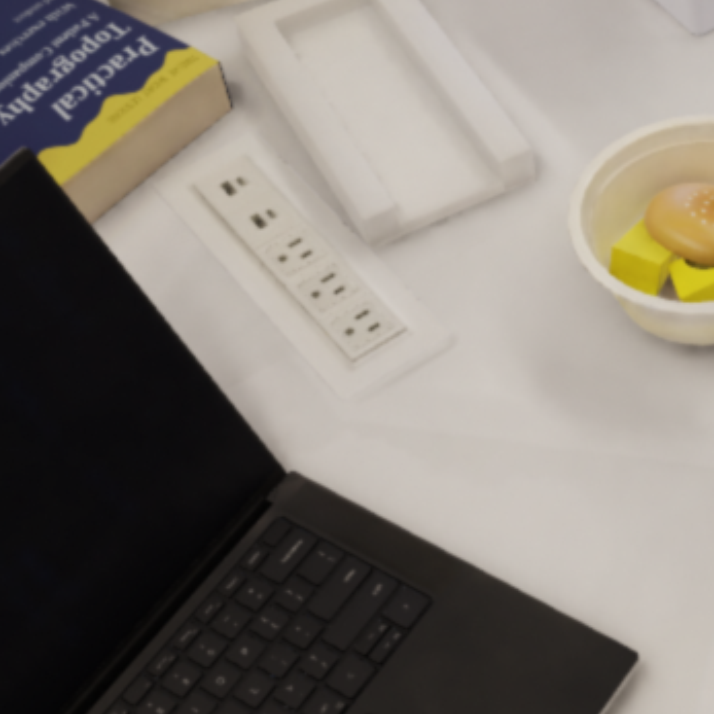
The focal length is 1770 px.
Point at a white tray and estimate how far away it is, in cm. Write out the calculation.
Position in the image: (391, 130)
Opposite edges: (305, 148), (456, 51)
Size in pixels = sqrt((456 - 305)**2 + (148 - 51)**2) = 179 px
True size ~ 11.6 cm
Depth = focal length * true size / size in pixels = 1770 * 11.6 / 179 = 114.7 cm
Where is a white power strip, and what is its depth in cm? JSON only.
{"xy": [309, 278], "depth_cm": 105.7}
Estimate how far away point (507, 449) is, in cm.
97.4
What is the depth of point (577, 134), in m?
1.125
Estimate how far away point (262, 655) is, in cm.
88.7
